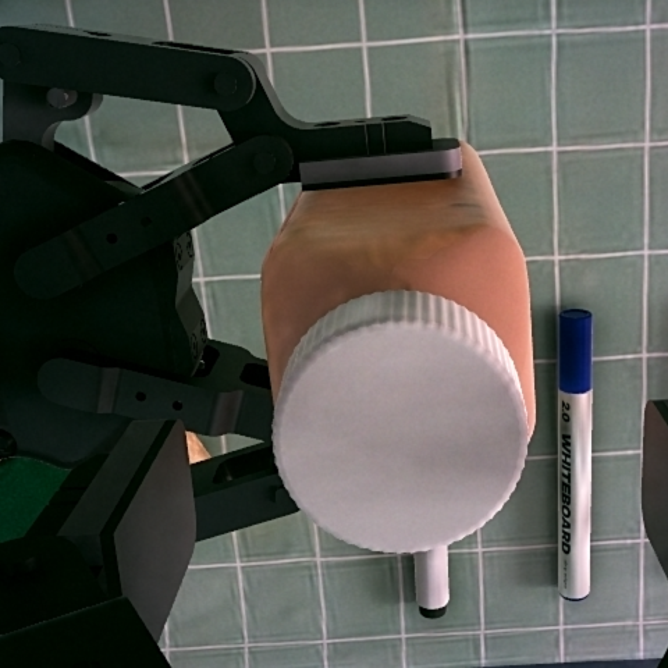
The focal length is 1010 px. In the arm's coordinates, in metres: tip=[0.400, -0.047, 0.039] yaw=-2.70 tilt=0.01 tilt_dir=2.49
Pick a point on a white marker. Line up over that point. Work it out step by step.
White marker: pixel (574, 546)
Going straight down, the gripper lands at: (415, 453)
Error right in the picture ≈ 0.071 m
Error up in the picture ≈ -0.178 m
Picture right, in the arm's axes = (cos(yaw), sin(yaw)) = (cos(-2.70), sin(-2.70)) = (-0.904, -0.427)
Picture up, in the arm's axes = (-sin(yaw), cos(yaw)) = (0.427, -0.904)
Move = error right × picture right + error up × picture up = 0.071 × (-0.904, -0.427) + (-0.178) × (0.427, -0.904) = (-0.140, 0.131) m
Goal = tip + move = (0.400, -0.047) + (-0.140, 0.131) = (0.260, 0.084) m
Length of the move = √((-0.140)² + 0.131²) = 0.192 m
Already lined up (within 0.02 m)? 0.192 ≥ 0.02, so no
